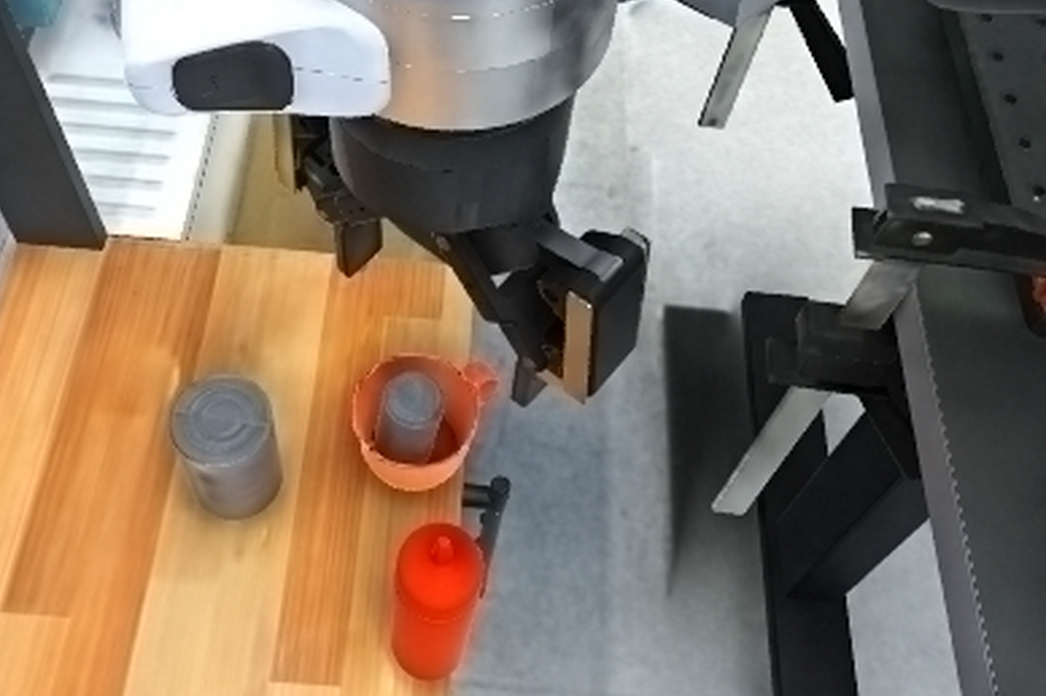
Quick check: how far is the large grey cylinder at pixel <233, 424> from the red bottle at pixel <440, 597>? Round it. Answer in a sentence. The real-world distance between the large grey cylinder at pixel <233, 424> and the red bottle at pixel <440, 597> is approximately 5 in.
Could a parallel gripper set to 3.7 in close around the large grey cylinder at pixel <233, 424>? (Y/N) Y
